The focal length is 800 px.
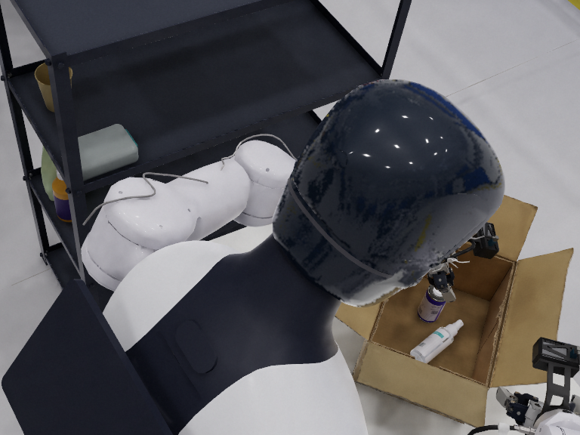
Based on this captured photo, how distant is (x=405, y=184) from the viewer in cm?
66.8

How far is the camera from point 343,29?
202.3 centimetres

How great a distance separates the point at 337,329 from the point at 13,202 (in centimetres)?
127.9

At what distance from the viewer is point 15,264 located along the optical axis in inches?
91.73

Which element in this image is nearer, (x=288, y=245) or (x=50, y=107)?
(x=288, y=245)

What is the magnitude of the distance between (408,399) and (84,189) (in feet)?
2.519

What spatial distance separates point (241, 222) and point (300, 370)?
504mm

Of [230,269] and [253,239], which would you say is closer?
[230,269]

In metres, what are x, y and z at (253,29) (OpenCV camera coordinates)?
(-0.092, -0.475, 2.011)

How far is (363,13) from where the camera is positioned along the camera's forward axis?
10.630ft

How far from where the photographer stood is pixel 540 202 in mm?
2734

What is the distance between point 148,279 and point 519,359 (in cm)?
81.9

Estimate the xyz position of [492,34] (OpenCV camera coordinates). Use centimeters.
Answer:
(83.5, -75.4, 326.6)

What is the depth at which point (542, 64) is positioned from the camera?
318.8 centimetres

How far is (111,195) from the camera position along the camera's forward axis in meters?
0.980

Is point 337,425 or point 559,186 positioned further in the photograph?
point 559,186

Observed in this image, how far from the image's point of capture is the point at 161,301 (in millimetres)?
830

